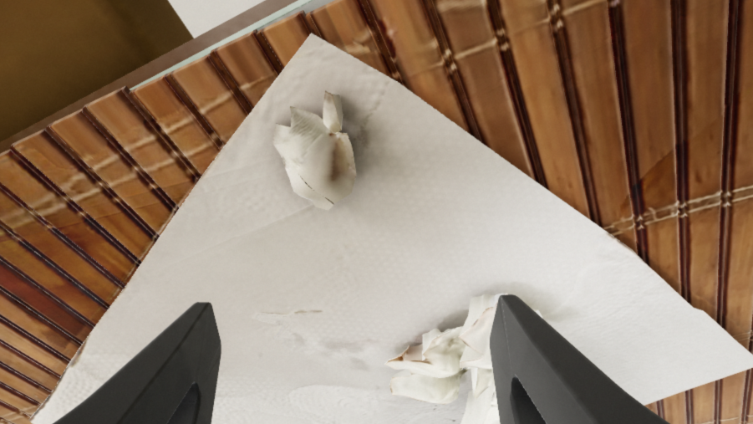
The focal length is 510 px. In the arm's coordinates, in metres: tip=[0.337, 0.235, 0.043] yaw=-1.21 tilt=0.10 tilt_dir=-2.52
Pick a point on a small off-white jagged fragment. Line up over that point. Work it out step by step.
Small off-white jagged fragment: at (322, 161)
Going straight down, the gripper lands at: (350, 172)
Gap right in the image ≈ -0.006 m
Gap up in the image ≈ 0.009 m
Image right, in the arm's axes = (cos(yaw), sin(yaw)) = (cos(-1.21), sin(-1.21)) = (0.353, -0.936)
Image up, in the arm's axes = (-sin(yaw), cos(yaw)) = (0.936, 0.353)
Move = gap right × image right + gap up × image up = -0.006 × (0.353, -0.936) + 0.009 × (0.936, 0.353) = (0.006, 0.009) m
Target = tip + move = (0.337, 0.235) + (0.006, 0.009) = (0.343, 0.244) m
Distance to move = √(0.006² + 0.009²) = 0.011 m
Lined up already (within 0.02 m)? 0.011 < 0.02, so yes
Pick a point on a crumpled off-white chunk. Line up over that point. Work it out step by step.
Crumpled off-white chunk: at (452, 348)
Going straight down, the gripper lands at: (350, 172)
Gap right in the image ≈ 0.035 m
Gap up in the image ≈ -0.071 m
Image right, in the arm's axes = (cos(yaw), sin(yaw)) = (cos(-1.21), sin(-1.21)) = (0.353, -0.936)
Image up, in the arm's axes = (-sin(yaw), cos(yaw)) = (0.936, 0.353)
Move = gap right × image right + gap up × image up = 0.035 × (0.353, -0.936) + (-0.071) × (0.936, 0.353) = (-0.054, -0.058) m
Target = tip + move = (0.337, 0.235) + (-0.054, -0.058) = (0.283, 0.177) m
Distance to move = √((-0.054)² + (-0.058)²) = 0.079 m
Lined up already (within 0.02 m)? 0.079 ≥ 0.02, so no
